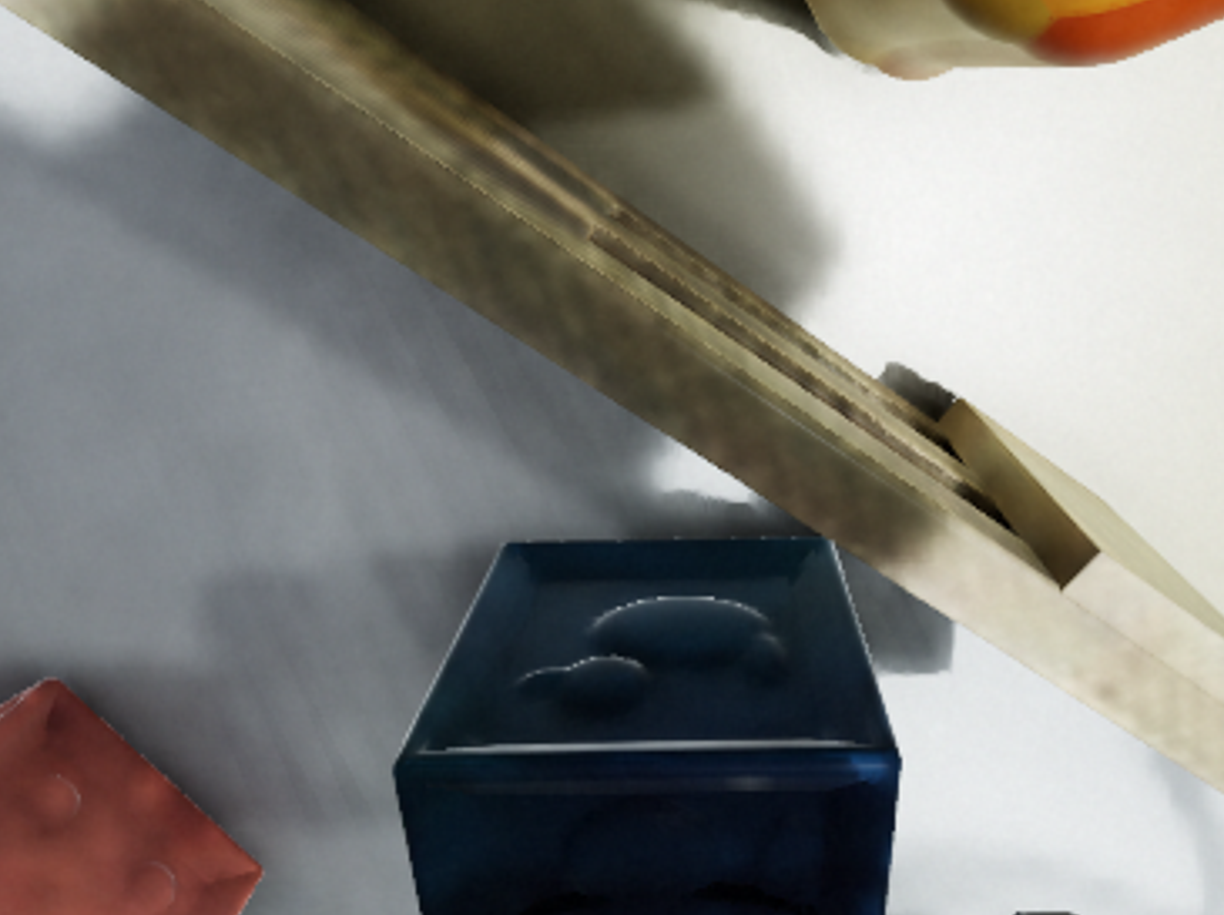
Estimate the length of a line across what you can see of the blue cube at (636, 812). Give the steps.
Physical span ≈ 5.3 cm
Edges: (402, 816), (898, 809)
Span in the image = √((898 - 402)² + (816 - 809)²) = 496 px
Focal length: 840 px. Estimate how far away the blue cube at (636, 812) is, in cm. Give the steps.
Depth = focal length × physical span / span in the image = 840 × 5.3 / 496 = 9.0 cm
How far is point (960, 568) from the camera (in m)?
0.079
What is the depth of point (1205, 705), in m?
0.086
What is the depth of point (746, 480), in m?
0.076
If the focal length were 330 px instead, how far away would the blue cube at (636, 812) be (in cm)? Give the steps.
Depth = focal length × physical span / span in the image = 330 × 5.3 / 496 = 3.5 cm
